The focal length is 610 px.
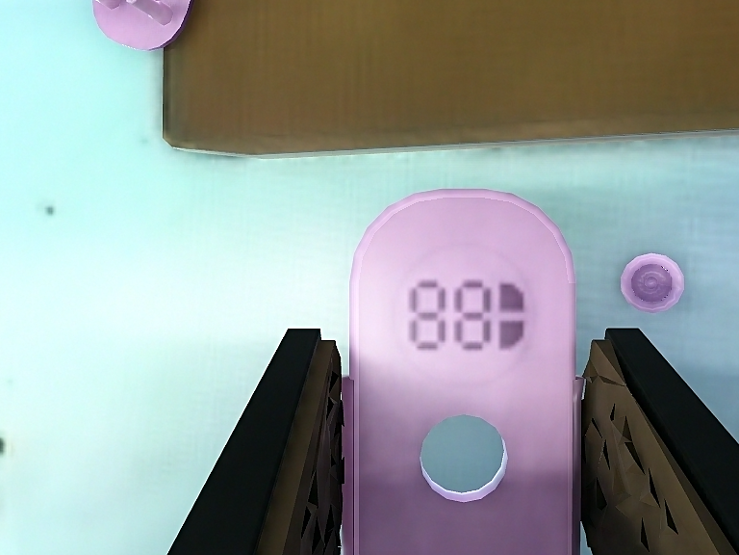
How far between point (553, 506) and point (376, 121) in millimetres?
86

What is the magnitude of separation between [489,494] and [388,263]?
3.0 cm

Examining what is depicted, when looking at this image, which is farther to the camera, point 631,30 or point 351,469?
point 631,30

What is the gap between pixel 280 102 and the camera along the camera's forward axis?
13.7 centimetres

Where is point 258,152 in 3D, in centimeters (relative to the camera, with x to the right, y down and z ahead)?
(-2.5, -2.8, 14.0)

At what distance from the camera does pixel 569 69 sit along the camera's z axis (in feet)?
0.380

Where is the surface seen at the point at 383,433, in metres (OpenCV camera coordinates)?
(0.002, 0.019, 0.074)

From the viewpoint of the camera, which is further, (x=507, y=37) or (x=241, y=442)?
(x=507, y=37)

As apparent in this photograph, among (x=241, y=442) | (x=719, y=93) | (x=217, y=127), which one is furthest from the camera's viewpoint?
(x=217, y=127)

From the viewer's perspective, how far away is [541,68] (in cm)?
11.8

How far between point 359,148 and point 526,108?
3.6cm

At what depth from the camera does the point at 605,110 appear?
0.114 meters

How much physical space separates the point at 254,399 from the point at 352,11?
0.098m

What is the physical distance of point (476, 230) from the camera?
0.238 feet

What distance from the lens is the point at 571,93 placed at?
0.116m

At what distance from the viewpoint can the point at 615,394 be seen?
0.064 metres

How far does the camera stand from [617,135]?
4.45 inches
